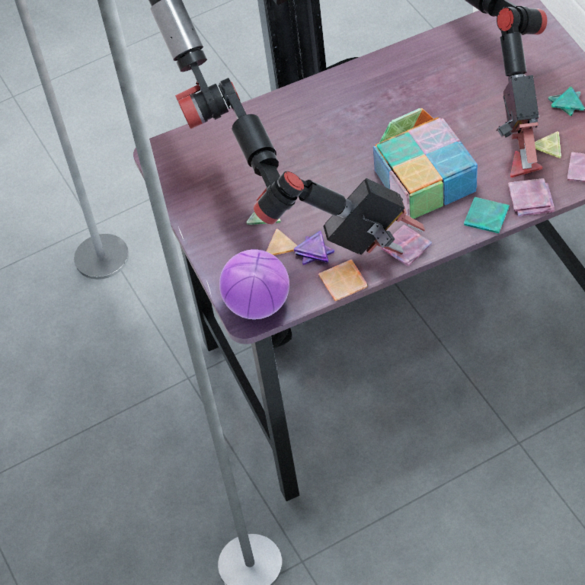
For the purple ball at [263, 279], is its width over 0.9 ft?

no

Give the depth of the pink square tile at [412, 244] relative to the camera. A rough figure will do.

10 ft

Does the green square tile at [486, 217] have a width larger than 0.1 ft?

yes

depth of the green square tile at [486, 217]
A rough figure will do.

10 ft

